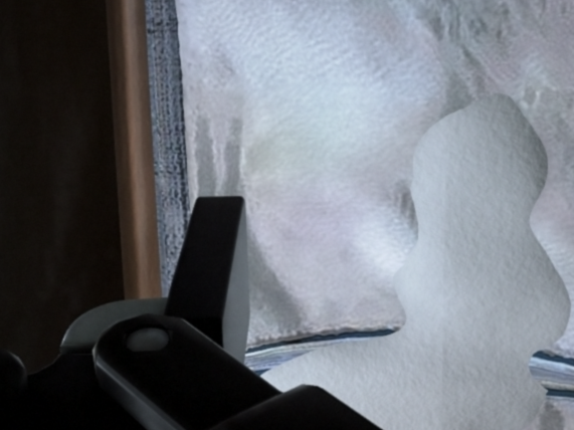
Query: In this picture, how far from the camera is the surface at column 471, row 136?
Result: about 304 mm
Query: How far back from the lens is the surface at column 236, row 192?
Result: about 323 mm
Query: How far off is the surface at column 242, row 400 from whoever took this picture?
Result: about 106 mm
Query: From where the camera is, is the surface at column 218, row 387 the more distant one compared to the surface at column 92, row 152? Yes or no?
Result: no
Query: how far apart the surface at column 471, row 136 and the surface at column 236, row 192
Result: about 71 mm
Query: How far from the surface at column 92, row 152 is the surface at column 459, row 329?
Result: about 280 mm
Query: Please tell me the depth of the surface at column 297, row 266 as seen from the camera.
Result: about 331 mm
